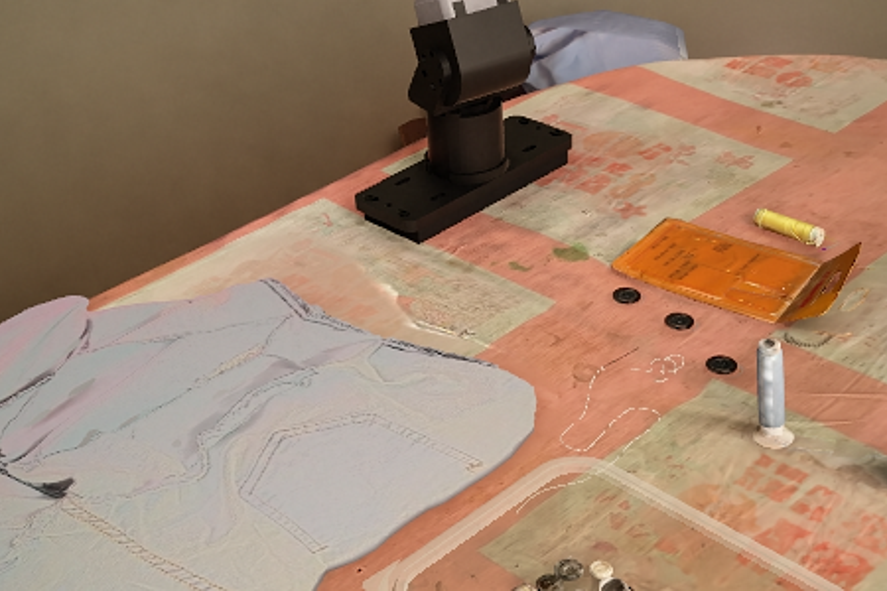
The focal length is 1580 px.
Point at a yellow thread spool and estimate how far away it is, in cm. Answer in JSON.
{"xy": [771, 225], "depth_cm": 121.9}
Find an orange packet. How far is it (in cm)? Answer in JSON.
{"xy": [765, 280], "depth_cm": 115.0}
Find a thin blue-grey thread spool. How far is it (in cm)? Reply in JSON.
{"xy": [769, 357], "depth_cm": 96.5}
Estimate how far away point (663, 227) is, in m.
1.236
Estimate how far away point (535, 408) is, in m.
1.029
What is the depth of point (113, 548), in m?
0.925
